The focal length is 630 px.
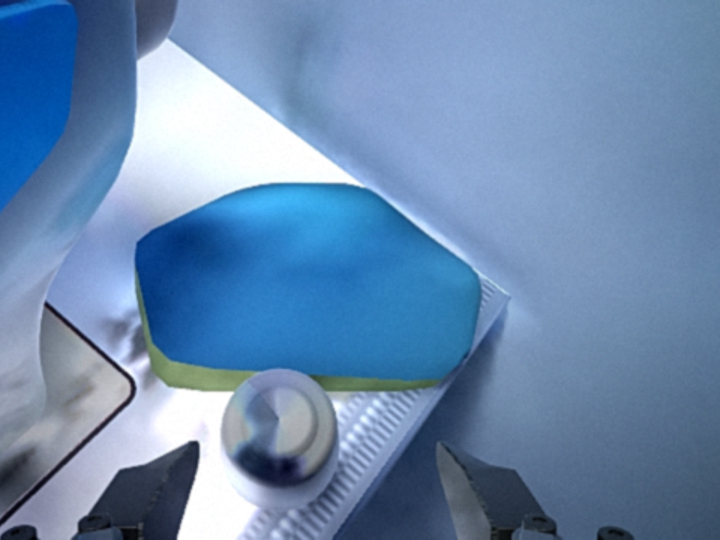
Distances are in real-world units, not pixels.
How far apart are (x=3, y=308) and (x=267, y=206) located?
0.165 metres

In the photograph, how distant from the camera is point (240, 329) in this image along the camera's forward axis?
0.305 m

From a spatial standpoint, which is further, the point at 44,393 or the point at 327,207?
the point at 327,207

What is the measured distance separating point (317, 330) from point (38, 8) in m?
0.208

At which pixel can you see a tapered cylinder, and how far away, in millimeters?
[275, 462], 235 millimeters

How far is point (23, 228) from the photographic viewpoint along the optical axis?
0.198 m

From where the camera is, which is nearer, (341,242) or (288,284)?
(288,284)

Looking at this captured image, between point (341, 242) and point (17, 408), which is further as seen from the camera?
point (341, 242)

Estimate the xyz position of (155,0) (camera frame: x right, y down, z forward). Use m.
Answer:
(-0.068, -0.090, 0.205)

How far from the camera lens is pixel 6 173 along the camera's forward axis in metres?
0.162

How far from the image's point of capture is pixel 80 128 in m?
0.190

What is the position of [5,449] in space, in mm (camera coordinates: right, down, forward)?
(-165, 84, 282)

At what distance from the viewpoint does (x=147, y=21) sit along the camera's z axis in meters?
0.207

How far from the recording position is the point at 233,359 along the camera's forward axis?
0.991 ft

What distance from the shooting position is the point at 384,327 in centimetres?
33.8

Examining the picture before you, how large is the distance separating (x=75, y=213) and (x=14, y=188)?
51 millimetres

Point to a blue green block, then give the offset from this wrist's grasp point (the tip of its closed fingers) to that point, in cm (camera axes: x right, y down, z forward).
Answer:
[252, 305], offset (-4.1, -3.6, 12.3)

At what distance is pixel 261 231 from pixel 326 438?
0.134m

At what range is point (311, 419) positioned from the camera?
0.777 feet
